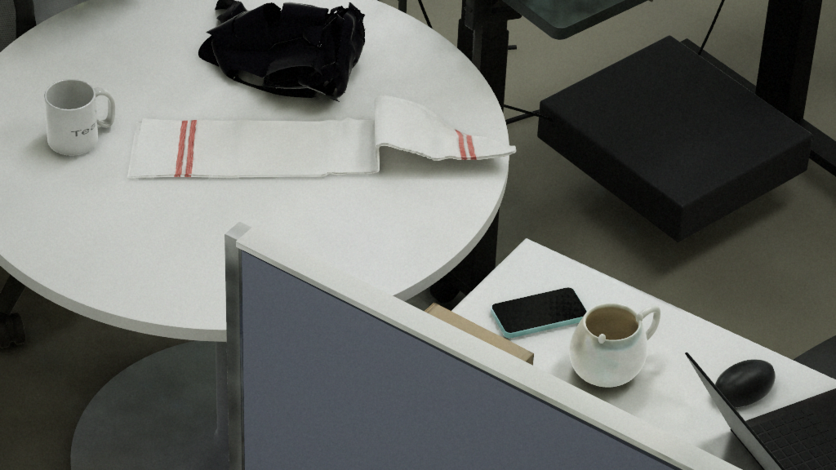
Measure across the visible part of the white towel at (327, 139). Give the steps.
Real size ≈ 52.6 cm
Edges: (130, 158), (452, 127)
Size in pixels = √((452 − 130)² + (158 − 127)²) = 323 px
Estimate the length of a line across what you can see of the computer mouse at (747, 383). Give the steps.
Real size ≈ 6.3 cm
Edges: (737, 363), (756, 401)
Size in pixels = √((756 − 737)² + (401 − 363)²) = 42 px
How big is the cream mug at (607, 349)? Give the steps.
Real size ≈ 12.7 cm
Edges: (595, 385), (624, 305)
Size in pixels = √((624 − 595)² + (385 − 305)²) = 85 px
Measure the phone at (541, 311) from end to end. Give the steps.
Real size ≈ 14.0 cm
Edges: (496, 322), (581, 302)
Size in pixels = √((581 − 496)² + (322 − 302)²) = 87 px
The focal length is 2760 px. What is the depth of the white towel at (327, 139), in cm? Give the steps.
Distance from the camera = focal length × real size / size in pixels = 2760 × 52.6 / 323 = 449.5 cm
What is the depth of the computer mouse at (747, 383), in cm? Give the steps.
Distance from the camera = focal length × real size / size in pixels = 2760 × 6.3 / 42 = 414.0 cm
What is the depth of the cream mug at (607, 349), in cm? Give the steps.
Distance from the camera = focal length × real size / size in pixels = 2760 × 12.7 / 85 = 412.4 cm
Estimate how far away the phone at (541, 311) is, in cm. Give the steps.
Distance from the camera = focal length × real size / size in pixels = 2760 × 14.0 / 87 = 444.1 cm
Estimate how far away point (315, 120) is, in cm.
455.8
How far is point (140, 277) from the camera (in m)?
4.256
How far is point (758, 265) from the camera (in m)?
5.440
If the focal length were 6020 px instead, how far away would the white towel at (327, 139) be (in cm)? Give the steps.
Distance from the camera = focal length × real size / size in pixels = 6020 × 52.6 / 323 = 980.3 cm
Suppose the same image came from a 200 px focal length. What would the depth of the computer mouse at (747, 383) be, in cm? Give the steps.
Distance from the camera = focal length × real size / size in pixels = 200 × 6.3 / 42 = 30.0 cm
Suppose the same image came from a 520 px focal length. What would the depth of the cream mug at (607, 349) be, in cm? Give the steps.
Distance from the camera = focal length × real size / size in pixels = 520 × 12.7 / 85 = 77.7 cm
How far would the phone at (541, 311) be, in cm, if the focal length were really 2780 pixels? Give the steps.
Distance from the camera = focal length × real size / size in pixels = 2780 × 14.0 / 87 = 447.4 cm
